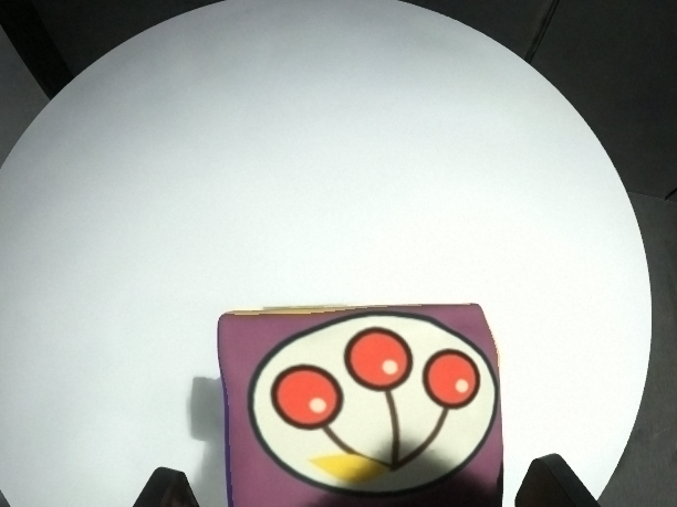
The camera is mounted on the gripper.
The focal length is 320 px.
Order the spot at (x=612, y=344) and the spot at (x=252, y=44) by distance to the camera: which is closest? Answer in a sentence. The spot at (x=612, y=344) is closest.
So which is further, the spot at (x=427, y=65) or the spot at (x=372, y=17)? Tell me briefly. The spot at (x=372, y=17), by depth.
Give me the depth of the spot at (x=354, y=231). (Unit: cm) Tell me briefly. 26.7 centimetres from the camera.
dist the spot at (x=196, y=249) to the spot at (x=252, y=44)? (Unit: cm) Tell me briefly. About 34.0 centimetres apart.
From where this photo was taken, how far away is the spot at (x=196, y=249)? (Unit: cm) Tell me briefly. 25.9 centimetres or so.
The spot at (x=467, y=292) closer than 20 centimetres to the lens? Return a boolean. false
